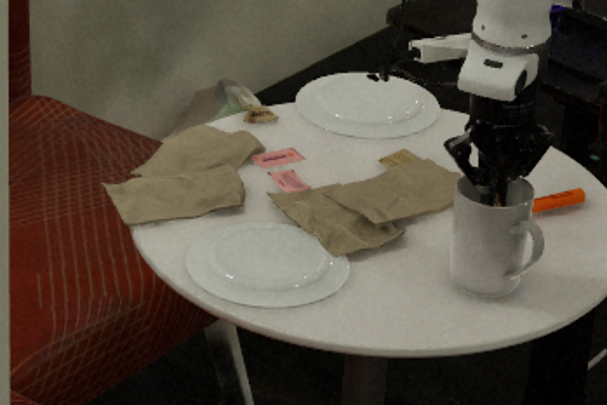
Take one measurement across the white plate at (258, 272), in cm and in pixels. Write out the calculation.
Real size ~ 18.9 cm
Edge pixels: (186, 265), (349, 265)
Apparent size = 349 - 186 = 163 px
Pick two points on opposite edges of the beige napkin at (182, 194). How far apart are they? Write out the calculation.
Real size ~ 16.1 cm
Edge pixels: (115, 205), (243, 186)
Apparent size = sqrt((243 - 115)**2 + (205 - 186)**2) = 129 px
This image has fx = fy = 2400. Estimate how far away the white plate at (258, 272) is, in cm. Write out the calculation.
Depth = focal length * real size / apparent size = 2400 * 18.9 / 163 = 278.3 cm
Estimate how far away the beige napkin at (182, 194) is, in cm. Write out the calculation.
Depth = focal length * real size / apparent size = 2400 * 16.1 / 129 = 299.5 cm
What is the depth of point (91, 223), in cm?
337.0
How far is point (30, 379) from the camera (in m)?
3.080
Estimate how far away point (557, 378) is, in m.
3.518
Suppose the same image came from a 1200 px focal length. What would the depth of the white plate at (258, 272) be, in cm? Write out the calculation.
Depth = focal length * real size / apparent size = 1200 * 18.9 / 163 = 139.1 cm
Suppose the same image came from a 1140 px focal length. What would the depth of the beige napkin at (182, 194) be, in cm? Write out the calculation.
Depth = focal length * real size / apparent size = 1140 * 16.1 / 129 = 142.3 cm
